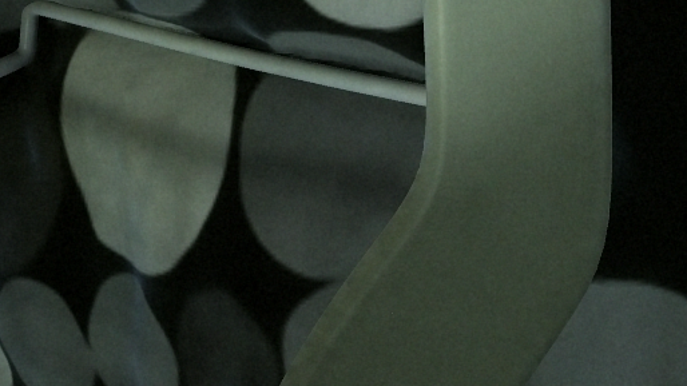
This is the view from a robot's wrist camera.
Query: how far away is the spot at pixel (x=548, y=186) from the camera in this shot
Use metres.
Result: 0.101
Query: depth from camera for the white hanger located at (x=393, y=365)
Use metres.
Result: 0.107
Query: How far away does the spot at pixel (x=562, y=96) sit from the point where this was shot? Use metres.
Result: 0.098
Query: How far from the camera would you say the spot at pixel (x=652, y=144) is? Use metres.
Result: 0.321
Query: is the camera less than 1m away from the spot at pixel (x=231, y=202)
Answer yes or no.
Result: Yes
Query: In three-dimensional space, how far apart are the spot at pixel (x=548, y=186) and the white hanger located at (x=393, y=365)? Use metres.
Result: 0.018
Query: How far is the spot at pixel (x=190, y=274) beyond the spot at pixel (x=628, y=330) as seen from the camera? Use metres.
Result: 0.103
